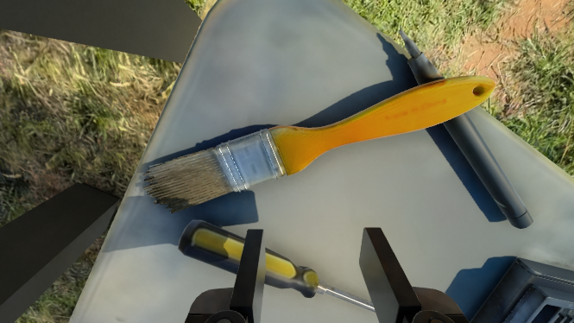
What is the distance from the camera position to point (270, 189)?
5.90 inches

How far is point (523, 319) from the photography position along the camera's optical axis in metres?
0.166

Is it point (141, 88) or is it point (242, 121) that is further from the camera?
point (141, 88)

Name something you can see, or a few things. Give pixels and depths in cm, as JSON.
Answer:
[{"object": "grey bit case", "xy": [498, 306], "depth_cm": 18.1}, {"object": "dark grey rod", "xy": [485, 160], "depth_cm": 14.3}, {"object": "paint brush", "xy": [251, 158], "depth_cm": 13.0}]

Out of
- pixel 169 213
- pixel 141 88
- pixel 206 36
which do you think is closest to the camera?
pixel 206 36

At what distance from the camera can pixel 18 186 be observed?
833 millimetres

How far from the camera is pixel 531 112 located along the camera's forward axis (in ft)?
2.984

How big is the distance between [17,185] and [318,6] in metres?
1.138

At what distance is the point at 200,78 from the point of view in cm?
12.9

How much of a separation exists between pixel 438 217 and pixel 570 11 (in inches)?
46.51

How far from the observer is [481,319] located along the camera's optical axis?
0.190m

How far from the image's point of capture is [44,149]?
80.4cm

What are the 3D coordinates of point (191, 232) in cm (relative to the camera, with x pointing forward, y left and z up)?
(13.6, 5.1, -3.8)

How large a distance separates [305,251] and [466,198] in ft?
0.352

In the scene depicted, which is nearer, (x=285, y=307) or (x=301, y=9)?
(x=301, y=9)

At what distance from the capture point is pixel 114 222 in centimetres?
15.0

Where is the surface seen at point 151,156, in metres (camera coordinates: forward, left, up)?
(0.139, 0.073, 0.002)

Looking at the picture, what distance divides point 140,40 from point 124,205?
41.6 cm
